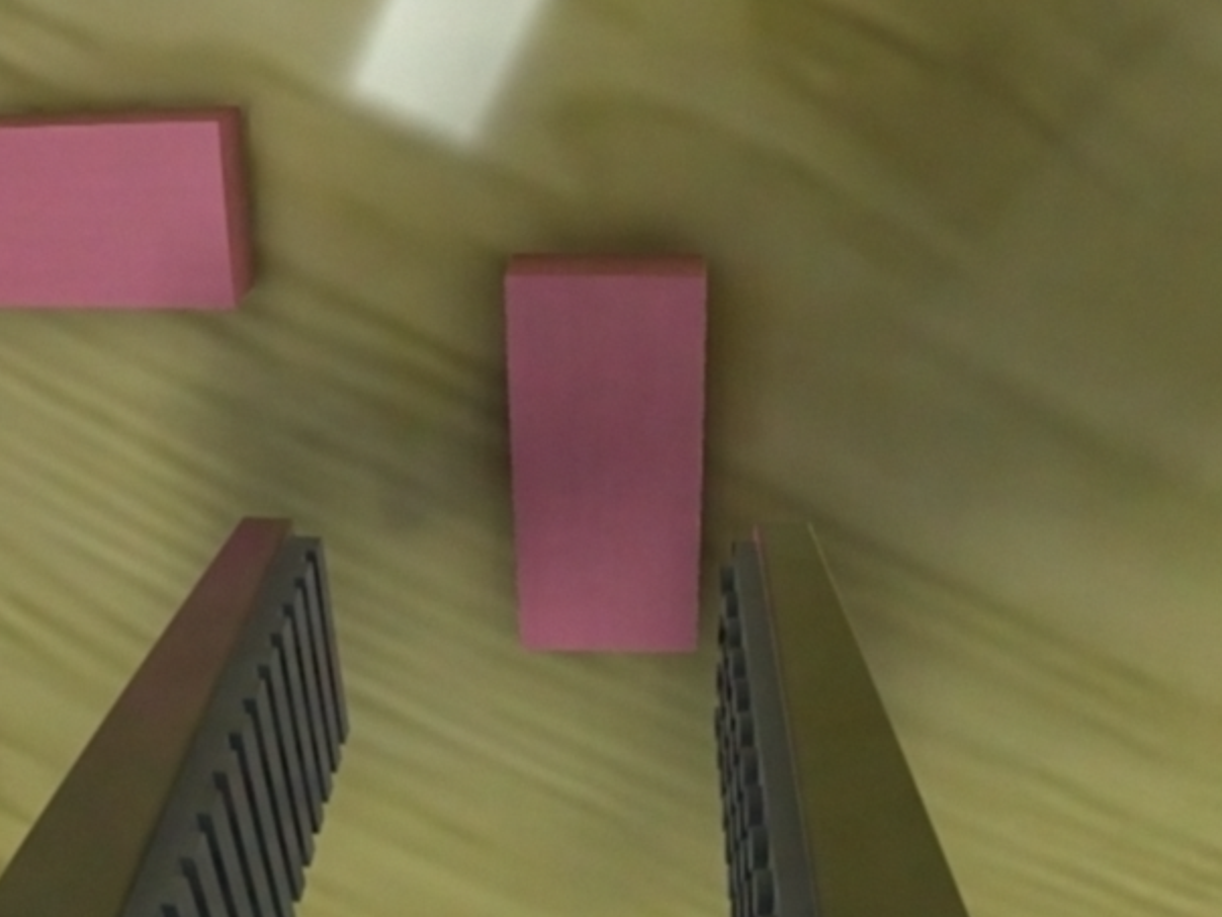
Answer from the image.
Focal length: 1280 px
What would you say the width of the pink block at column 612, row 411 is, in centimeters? 2.0 cm
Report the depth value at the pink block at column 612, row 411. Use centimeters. 13.1 cm
